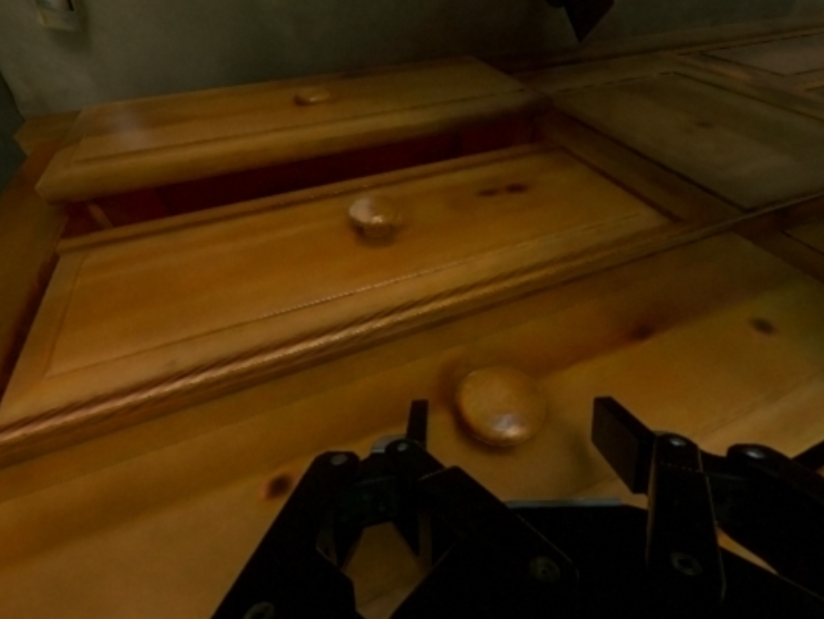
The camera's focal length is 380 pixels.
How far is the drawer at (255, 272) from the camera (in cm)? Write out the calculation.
Physical span ≈ 51.9 cm
Edge pixels: (25, 341), (596, 172)
Apparent span = √((596 - 25)² + (341 - 172)²) = 595 px
Depth = focal length · physical span / apparent span = 380 · 51.9 / 595 = 33.1 cm
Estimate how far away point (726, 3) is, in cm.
83.8
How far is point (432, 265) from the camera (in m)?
0.310
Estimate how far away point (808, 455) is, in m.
0.329
